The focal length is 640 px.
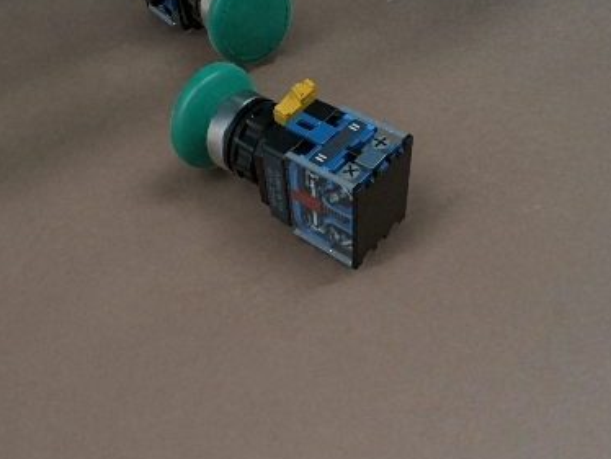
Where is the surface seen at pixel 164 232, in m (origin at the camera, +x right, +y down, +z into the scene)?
(-0.049, 0.001, 0.224)

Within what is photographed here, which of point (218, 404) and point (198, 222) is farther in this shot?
point (198, 222)

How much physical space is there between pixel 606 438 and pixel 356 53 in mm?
184

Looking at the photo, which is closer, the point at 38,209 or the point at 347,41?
the point at 38,209

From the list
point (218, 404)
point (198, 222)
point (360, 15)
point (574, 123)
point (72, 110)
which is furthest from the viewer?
point (360, 15)

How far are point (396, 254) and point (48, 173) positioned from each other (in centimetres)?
13.8

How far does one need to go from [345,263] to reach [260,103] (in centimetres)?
5.9

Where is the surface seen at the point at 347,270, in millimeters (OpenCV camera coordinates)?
(13, 13, 208)

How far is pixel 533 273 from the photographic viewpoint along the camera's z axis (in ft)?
0.664

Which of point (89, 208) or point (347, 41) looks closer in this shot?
point (89, 208)

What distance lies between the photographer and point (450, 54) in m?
0.279

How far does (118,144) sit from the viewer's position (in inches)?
10.09

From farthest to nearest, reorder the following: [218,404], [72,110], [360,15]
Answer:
1. [360,15]
2. [72,110]
3. [218,404]

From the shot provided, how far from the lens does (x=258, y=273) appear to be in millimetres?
209

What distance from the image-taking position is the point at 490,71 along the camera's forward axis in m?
0.270

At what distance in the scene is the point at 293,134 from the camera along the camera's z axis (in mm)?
198

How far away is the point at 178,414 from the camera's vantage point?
17.9cm

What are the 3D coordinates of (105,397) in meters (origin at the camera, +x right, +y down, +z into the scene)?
(-0.058, 0.049, 0.183)

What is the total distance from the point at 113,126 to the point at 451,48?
0.147 m

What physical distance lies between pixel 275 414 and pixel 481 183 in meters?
0.110

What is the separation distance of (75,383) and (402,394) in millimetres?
96

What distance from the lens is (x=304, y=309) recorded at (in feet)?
0.653

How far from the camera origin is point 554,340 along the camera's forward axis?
0.187 m
